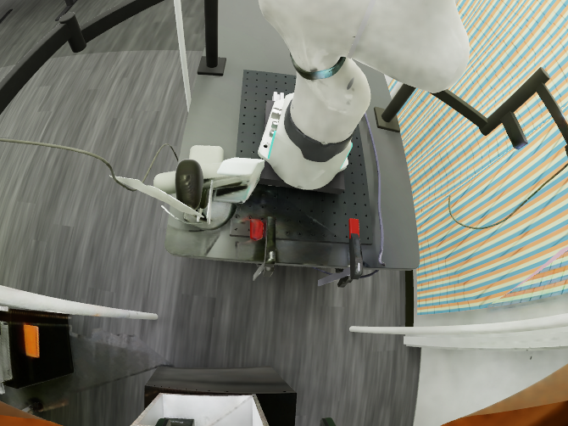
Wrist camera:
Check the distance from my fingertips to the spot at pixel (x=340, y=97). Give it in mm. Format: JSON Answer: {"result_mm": 361}
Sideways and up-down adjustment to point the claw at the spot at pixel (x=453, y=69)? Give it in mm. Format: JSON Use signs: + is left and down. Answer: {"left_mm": -213, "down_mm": -285}
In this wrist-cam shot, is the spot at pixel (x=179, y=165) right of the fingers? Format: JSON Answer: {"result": false}
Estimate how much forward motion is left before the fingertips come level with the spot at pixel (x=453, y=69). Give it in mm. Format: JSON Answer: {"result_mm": 34}
